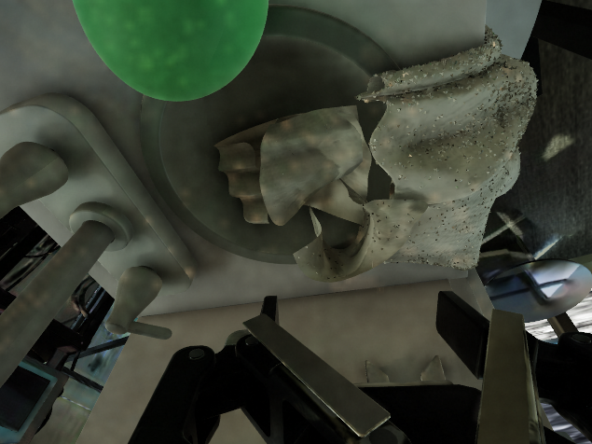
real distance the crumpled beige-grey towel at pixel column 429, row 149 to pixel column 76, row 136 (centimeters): 19
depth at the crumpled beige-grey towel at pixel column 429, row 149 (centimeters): 16
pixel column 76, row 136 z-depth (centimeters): 17
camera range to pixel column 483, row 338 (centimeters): 12
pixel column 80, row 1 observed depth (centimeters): 10
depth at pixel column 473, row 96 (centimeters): 15
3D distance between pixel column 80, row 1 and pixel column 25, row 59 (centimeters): 10
